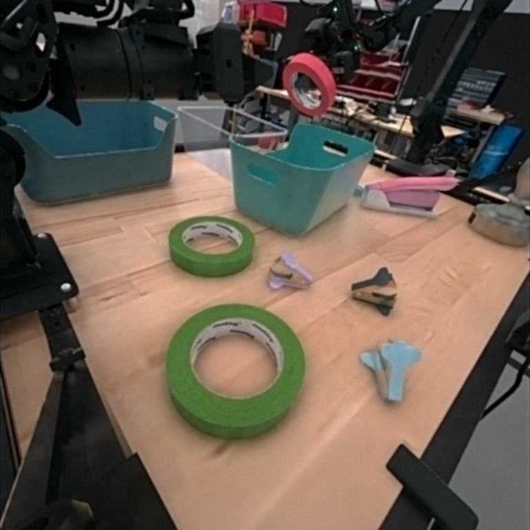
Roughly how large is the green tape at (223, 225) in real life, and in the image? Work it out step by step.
Real size: about 11.2 cm
Edge pixels: (169, 247), (254, 247)
Size in the image = 254 - 169 = 85 px
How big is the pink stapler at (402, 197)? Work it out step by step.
Real size: about 15.7 cm
Edge pixels: (361, 197), (439, 197)
Size in the image = 439 - 361 = 78 px
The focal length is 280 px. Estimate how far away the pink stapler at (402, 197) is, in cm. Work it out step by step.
Depth = focal length * real size / size in the image = 280 * 15.7 / 78 = 56.4 cm
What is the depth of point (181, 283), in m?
0.351
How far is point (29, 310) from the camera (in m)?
0.262
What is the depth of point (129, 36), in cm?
25.1
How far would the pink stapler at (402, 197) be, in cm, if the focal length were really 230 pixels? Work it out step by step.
Depth = focal length * real size / size in the image = 230 * 15.7 / 78 = 46.3 cm
